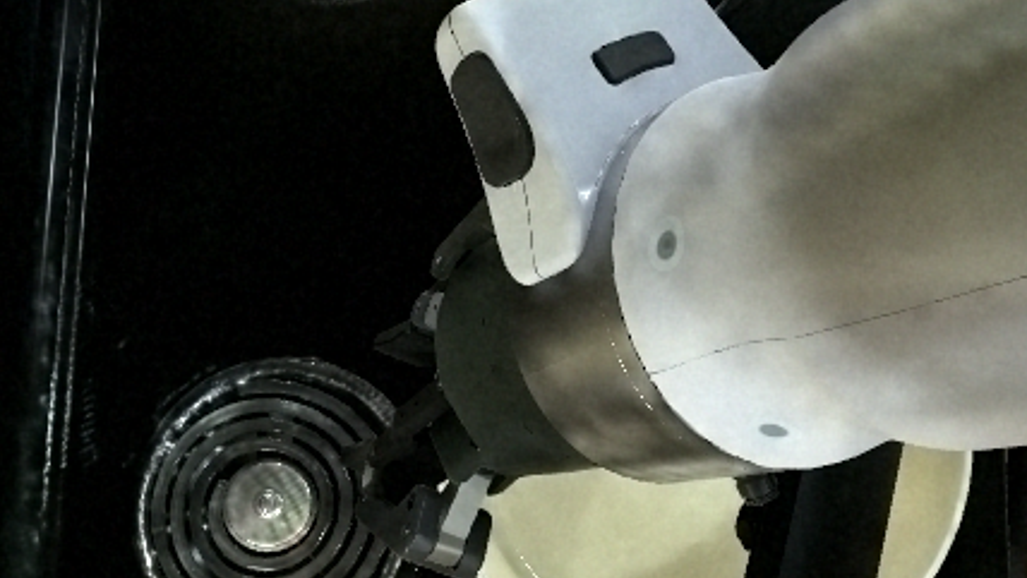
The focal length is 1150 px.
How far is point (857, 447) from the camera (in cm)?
23.9
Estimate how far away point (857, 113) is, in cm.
17.9
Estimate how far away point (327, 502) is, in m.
0.67
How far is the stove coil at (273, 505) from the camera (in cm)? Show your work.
True span ~ 12.2 cm
Endpoints: (151, 518), (352, 497)
Apparent span = sqrt((352 - 151)**2 + (518 - 497)**2) = 202 px
Distance from the camera = focal length * true span / apparent span = 1150 * 12.2 / 202 = 69.5 cm
